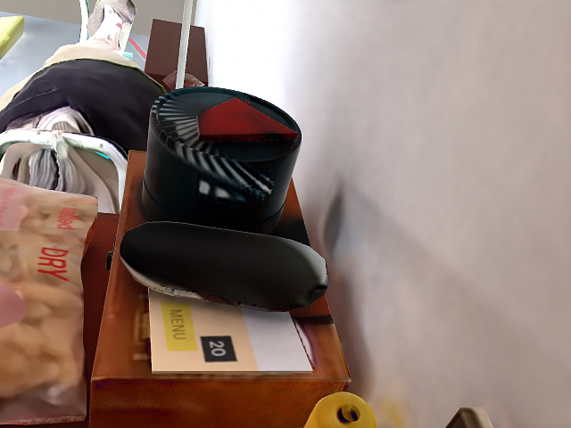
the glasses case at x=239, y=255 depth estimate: 14.2 inches
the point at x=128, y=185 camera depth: 18.8 inches
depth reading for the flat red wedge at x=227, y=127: 16.3 inches
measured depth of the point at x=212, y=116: 16.7 inches
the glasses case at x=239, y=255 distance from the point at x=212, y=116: 5.0 inches
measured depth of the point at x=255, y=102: 19.1 inches
